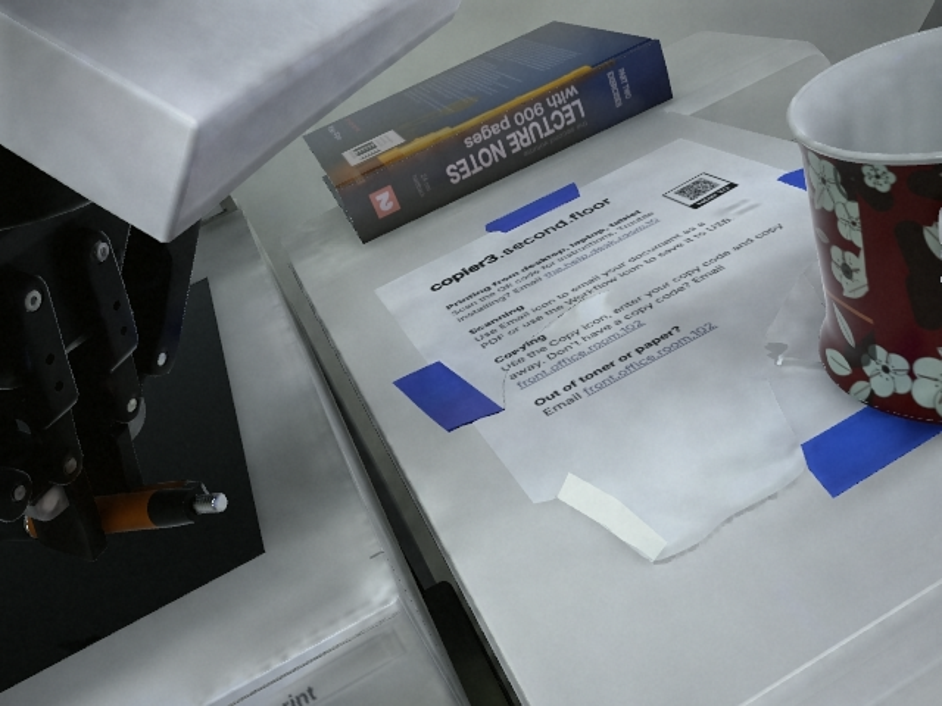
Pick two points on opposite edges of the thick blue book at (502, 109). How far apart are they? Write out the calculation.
True size ~ 24.0 cm
Endpoints: (331, 191), (651, 39)
Size in pixels = sqrt((651 - 331)**2 + (191 - 39)**2) = 354 px
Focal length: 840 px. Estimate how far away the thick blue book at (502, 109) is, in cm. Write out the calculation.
Depth = focal length * true size / size in pixels = 840 * 24.0 / 354 = 56.9 cm
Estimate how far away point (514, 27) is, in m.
0.834
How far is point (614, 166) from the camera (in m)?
0.521
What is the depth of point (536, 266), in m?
0.444
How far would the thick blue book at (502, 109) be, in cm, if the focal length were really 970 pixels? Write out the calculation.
Depth = focal length * true size / size in pixels = 970 * 24.0 / 354 = 65.8 cm
